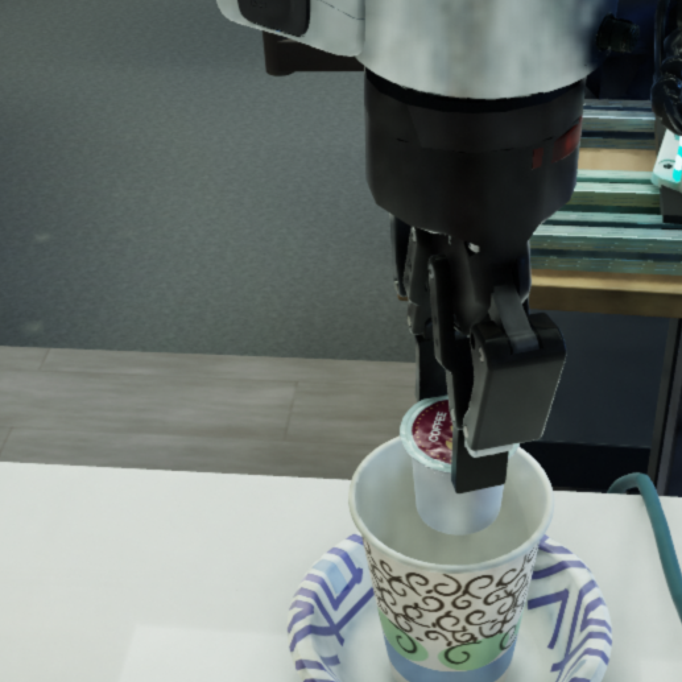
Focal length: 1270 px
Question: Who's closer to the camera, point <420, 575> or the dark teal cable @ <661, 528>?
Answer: point <420, 575>

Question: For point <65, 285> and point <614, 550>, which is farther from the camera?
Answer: point <65, 285>

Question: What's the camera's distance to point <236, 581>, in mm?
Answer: 667 mm

